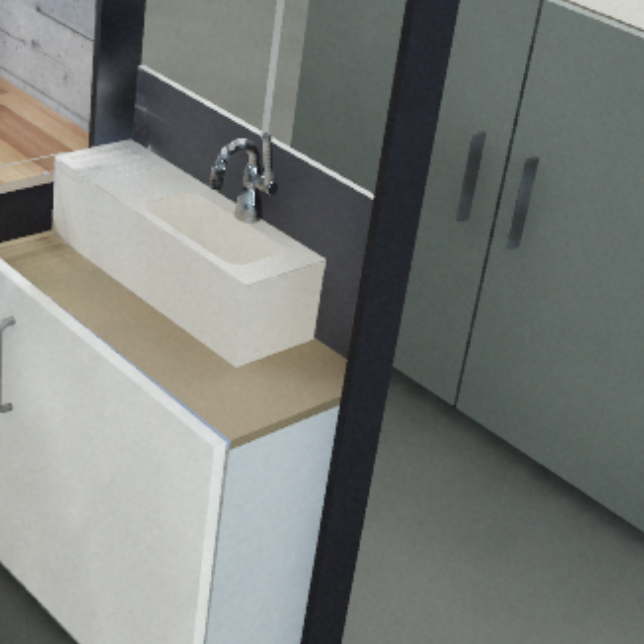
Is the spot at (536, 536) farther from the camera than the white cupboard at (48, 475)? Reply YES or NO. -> YES.
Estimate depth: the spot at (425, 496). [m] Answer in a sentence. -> Along the camera's viewing axis, the spot at (425, 496) is 2.04 m out.
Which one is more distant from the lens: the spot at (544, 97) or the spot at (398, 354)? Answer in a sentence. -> Depth comparison of the spot at (544, 97) and the spot at (398, 354): the farther is the spot at (398, 354).
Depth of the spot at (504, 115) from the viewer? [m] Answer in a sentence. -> The camera is separated from the spot at (504, 115) by 1.95 m.
